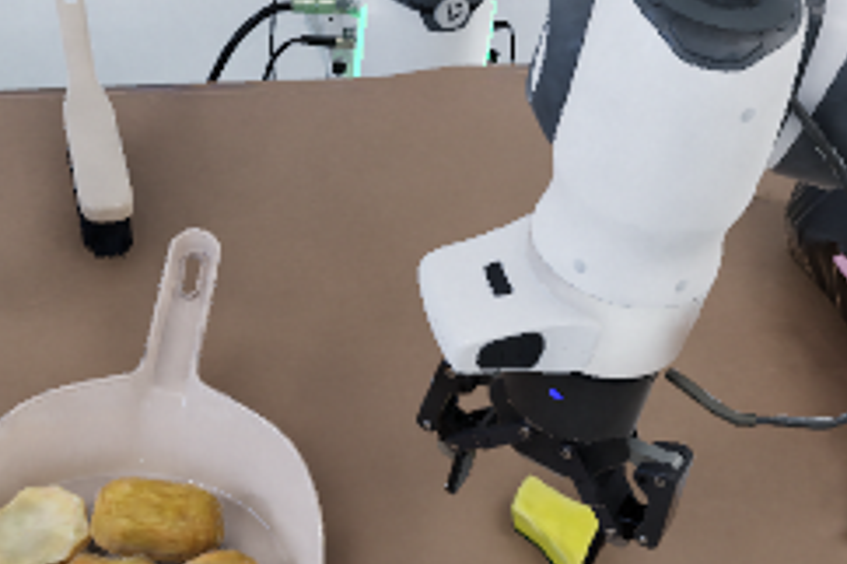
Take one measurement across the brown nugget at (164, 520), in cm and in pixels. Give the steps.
True size ~ 7.7 cm
Edge pixels: (95, 511), (223, 528)
Size in the image = sqrt((223 - 95)**2 + (528 - 511)**2) = 129 px
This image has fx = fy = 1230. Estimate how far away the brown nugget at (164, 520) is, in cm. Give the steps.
Distance = focal length * true size / size in the image = 1230 * 7.7 / 129 = 73.4 cm
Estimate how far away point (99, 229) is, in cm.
91.2
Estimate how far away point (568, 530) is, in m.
0.796
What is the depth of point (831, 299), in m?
1.008
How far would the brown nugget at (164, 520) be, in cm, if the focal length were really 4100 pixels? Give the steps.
Distance = focal length * true size / size in the image = 4100 * 7.7 / 129 = 244.7 cm
